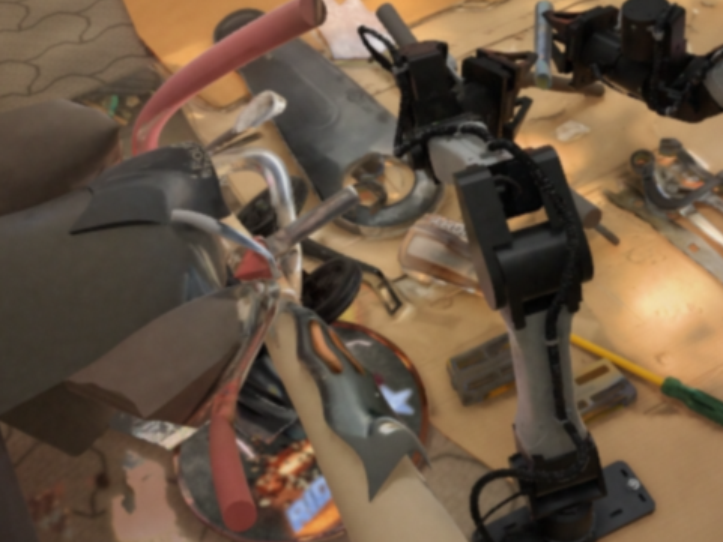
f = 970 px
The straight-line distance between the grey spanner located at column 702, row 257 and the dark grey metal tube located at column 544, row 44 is 36 cm.
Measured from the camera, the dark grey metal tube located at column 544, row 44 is 127 cm away.
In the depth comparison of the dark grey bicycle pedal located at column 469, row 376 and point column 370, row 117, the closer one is the dark grey bicycle pedal located at column 469, row 376.
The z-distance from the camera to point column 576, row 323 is 127 cm.
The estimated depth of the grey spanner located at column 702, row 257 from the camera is 131 cm.
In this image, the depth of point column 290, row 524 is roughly 112 cm.
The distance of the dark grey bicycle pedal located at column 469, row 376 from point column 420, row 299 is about 16 cm.
